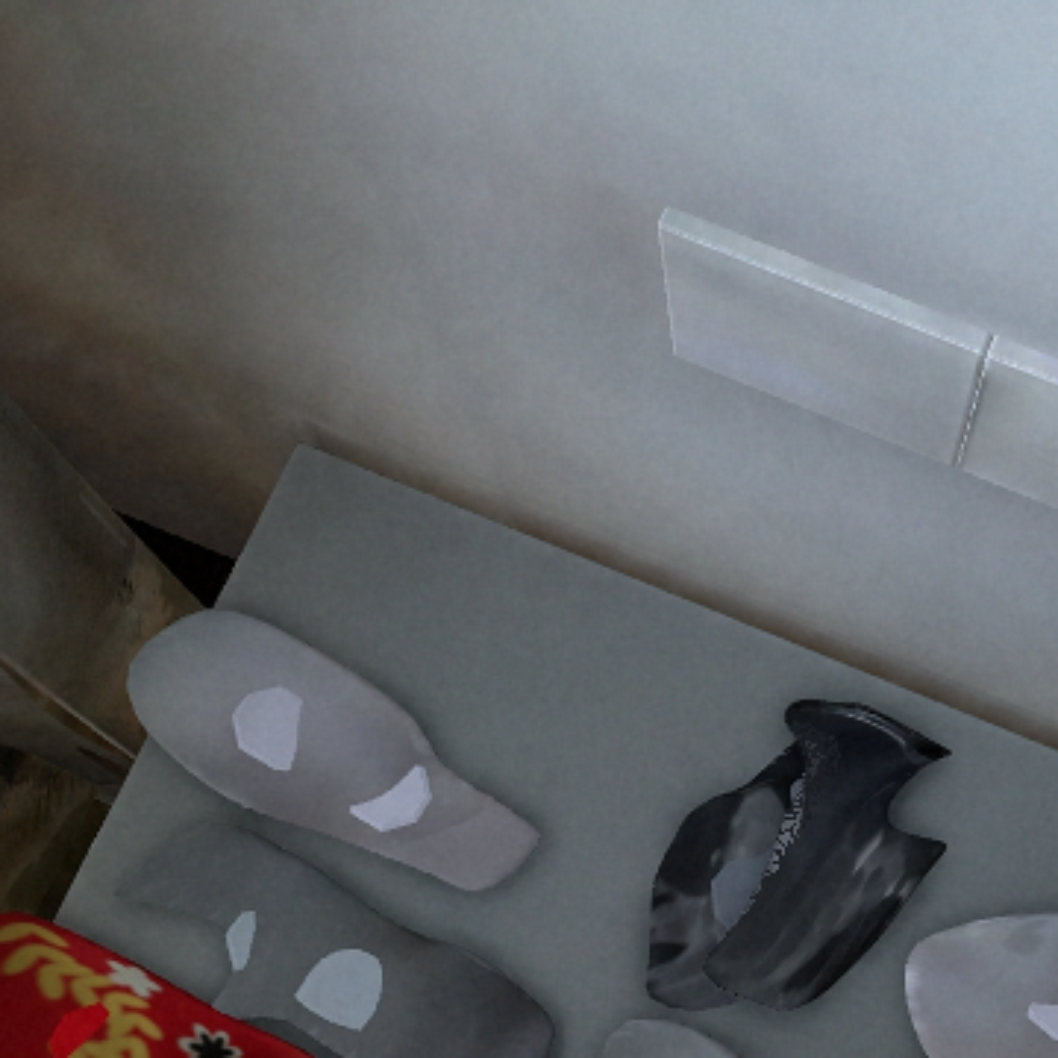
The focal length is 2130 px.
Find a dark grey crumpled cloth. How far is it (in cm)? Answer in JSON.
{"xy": [800, 841], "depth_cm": 77.8}
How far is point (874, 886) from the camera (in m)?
0.78
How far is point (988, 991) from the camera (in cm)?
76.9
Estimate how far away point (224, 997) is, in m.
0.76
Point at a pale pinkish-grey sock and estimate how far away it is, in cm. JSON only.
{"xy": [265, 712], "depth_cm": 78.8}
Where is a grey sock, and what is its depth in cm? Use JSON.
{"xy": [330, 988], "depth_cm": 76.1}
